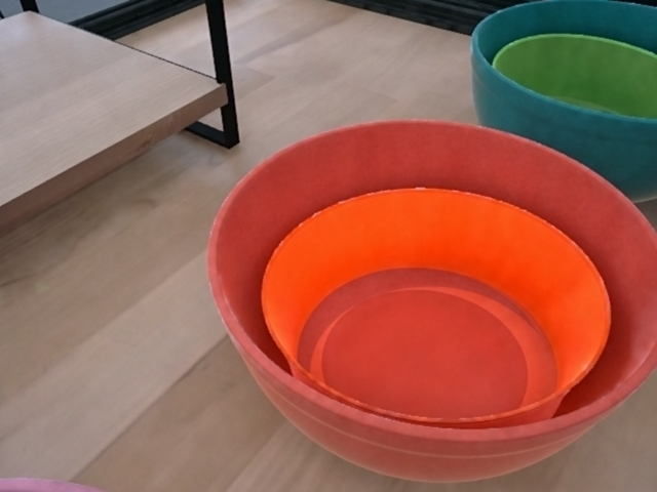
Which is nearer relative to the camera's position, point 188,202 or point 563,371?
point 563,371

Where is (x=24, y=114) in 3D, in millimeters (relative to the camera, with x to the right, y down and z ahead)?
(-163, -71, 301)

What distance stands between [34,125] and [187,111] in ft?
0.256

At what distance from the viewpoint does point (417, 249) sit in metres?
0.255

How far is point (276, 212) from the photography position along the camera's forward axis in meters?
0.229

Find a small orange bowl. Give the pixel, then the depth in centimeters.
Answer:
(376, 342), 23.2 centimeters

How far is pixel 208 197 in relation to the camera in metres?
0.321

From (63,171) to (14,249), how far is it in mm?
60

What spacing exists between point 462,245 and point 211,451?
0.438 ft

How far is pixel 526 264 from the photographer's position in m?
0.230

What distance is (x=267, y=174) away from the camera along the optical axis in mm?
217

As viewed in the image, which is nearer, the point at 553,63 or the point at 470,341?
the point at 470,341

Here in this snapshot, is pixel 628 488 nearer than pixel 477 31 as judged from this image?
Yes

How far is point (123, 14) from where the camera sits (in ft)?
1.579

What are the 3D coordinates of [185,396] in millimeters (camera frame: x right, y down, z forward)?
(-57, 60, 226)

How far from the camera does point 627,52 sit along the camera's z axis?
33.9cm

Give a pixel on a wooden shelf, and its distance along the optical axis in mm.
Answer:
(99, 118), 297 mm

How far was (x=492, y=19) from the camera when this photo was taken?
0.323 meters

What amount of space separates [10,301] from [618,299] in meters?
0.259
